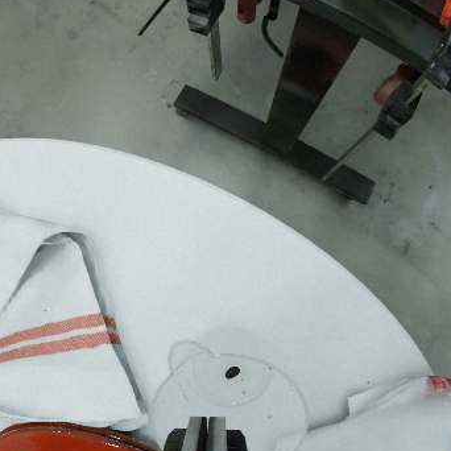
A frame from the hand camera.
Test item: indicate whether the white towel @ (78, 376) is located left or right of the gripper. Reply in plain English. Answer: Compared with the jaws, the white towel @ (78, 376) is off to the left.
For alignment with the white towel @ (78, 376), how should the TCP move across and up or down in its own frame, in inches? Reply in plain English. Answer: The in-plane displacement from the gripper axis to the white towel @ (78, 376) amounts to 4.2 in left and 1.1 in down.
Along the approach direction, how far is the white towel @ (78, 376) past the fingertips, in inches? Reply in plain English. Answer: The approach-axis offset between the TCP and the white towel @ (78, 376) is 4.3 in.
